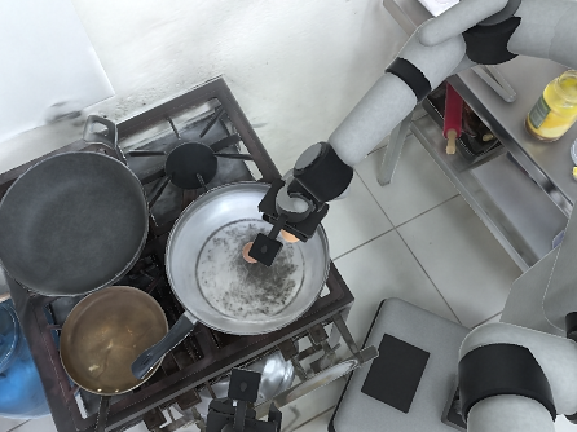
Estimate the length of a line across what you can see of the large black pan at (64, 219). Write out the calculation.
Real size ≈ 31.2 cm
Edge pixels: (71, 151), (71, 297)
Size in the image = 297 − 151 = 146 px
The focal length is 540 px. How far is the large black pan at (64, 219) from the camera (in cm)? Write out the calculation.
Depth = focal length × real size / size in the image = 540 × 31.2 / 146 = 115.4 cm
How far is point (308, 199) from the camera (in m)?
0.756
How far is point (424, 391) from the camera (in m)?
1.623
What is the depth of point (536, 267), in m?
0.852
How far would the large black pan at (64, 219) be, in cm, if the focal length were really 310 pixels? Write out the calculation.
Depth = focal length × real size / size in the image = 310 × 31.2 / 146 = 66.2 cm
